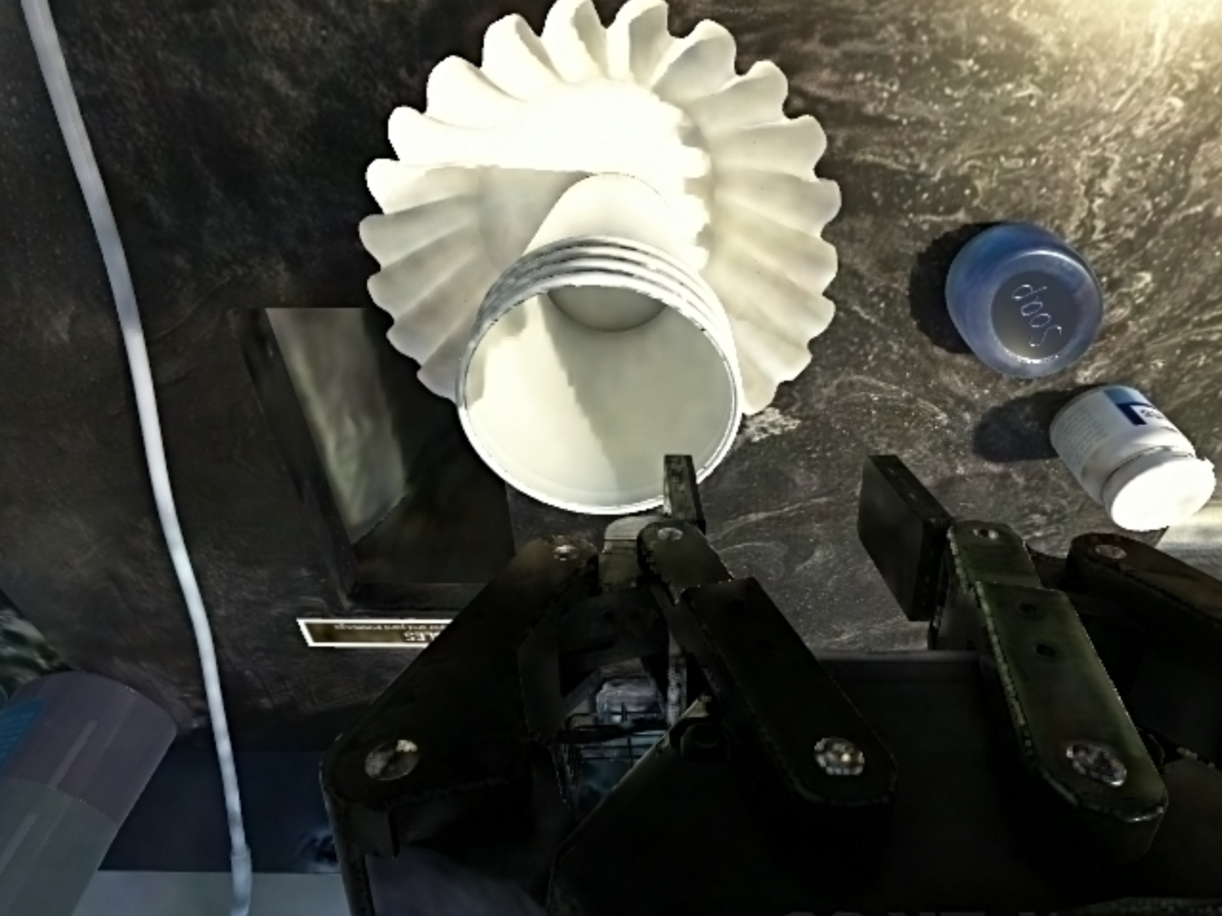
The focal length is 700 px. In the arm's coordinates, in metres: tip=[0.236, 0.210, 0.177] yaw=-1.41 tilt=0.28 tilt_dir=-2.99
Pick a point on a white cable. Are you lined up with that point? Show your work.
White cable: at (54, 64)
Going straight down, the gripper lands at: (711, 214)
Gap right in the image ≈ -0.248 m
Gap up in the image ≈ 0.066 m
Image right, in the arm's axes = (cos(yaw), sin(yaw)) = (cos(-1.41), sin(-1.41)) = (0.160, -0.987)
Image up, in the arm's axes = (-sin(yaw), cos(yaw)) = (0.987, 0.160)
Move = gap right × image right + gap up × image up = -0.248 × (0.160, -0.987) + 0.066 × (0.987, 0.160) = (0.025, 0.255) m
Goal = tip + move = (0.236, 0.210) + (0.025, 0.255) = (0.261, 0.465) m
Length of the move = √(0.025² + 0.255²) = 0.256 m
Lined up (within 0.02 m)? 0.256 ≥ 0.02, so no
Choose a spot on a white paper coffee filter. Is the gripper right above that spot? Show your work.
White paper coffee filter: at (503, 169)
Going straight down, the gripper lands at: (711, 214)
Gap right in the image ≈ -0.090 m
Gap up in the image ≈ 0.020 m
Image right, in the arm's axes = (cos(yaw), sin(yaw)) = (cos(-1.41), sin(-1.41)) = (0.160, -0.987)
Image up, in the arm's axes = (-sin(yaw), cos(yaw)) = (0.987, 0.160)
Move = gap right × image right + gap up × image up = -0.090 × (0.160, -0.987) + 0.020 × (0.987, 0.160) = (0.005, 0.092) m
Goal = tip + move = (0.236, 0.210) + (0.005, 0.092) = (0.241, 0.302) m
Length of the move = √(0.005² + 0.092²) = 0.092 m
Lined up (within 0.02 m)? 0.092 ≥ 0.02, so no
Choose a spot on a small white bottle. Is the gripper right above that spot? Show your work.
Small white bottle: at (1125, 419)
Going straight down, the gripper lands at: (711, 214)
Gap right in the image ≈ 0.205 m
Gap up in the image ≈ -0.091 m
Image right, in the arm's axes = (cos(yaw), sin(yaw)) = (cos(-1.41), sin(-1.41)) = (0.160, -0.987)
Image up, in the arm's axes = (-sin(yaw), cos(yaw)) = (0.987, 0.160)
Move = gap right × image right + gap up × image up = 0.205 × (0.160, -0.987) + (-0.091) × (0.987, 0.160) = (-0.057, -0.217) m
Goal = tip + move = (0.236, 0.210) + (-0.057, -0.217) = (0.179, -0.007) m
Length of the move = √((-0.057)² + (-0.217)²) = 0.224 m
Lined up (within 0.02 m)? 0.224 ≥ 0.02, so no
